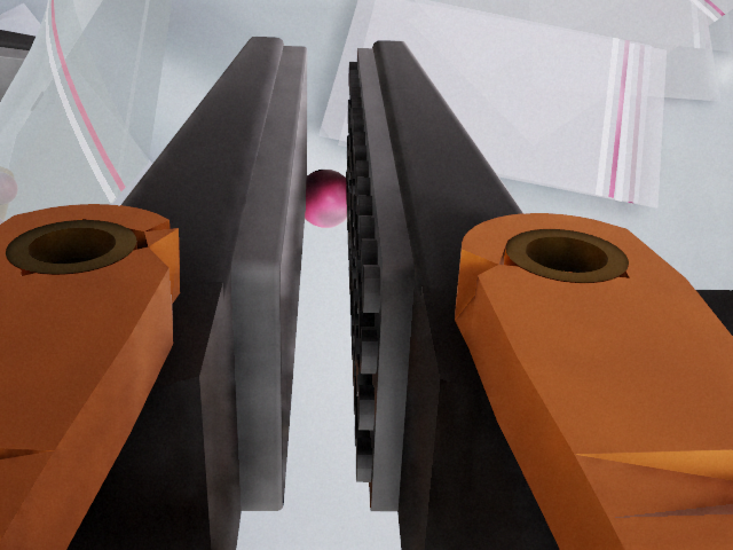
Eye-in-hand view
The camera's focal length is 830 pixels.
- Of the spot at pixel (477, 183) and the empty clear zip bag @ (654, 101), which lies nearer to the camera?
- The spot at pixel (477, 183).
- does the spot at pixel (322, 511) sit closer to the lens than the spot at pixel (217, 214) does
Write 1 for yes and 0 for no.
- 0
- How far does the spot at pixel (274, 480) lie from the point of view of this shot in inches?
- 2.3 inches.
- Estimate the camera's range to the spot at pixel (236, 89). Use inches.
- 3.3 inches.
- Work out how far the spot at pixel (202, 152) is from the camera's viewpoint. Use inches.
- 2.6 inches.
- Tell me the distance between the camera and the spot at pixel (416, 133). Use inches.
- 2.8 inches.
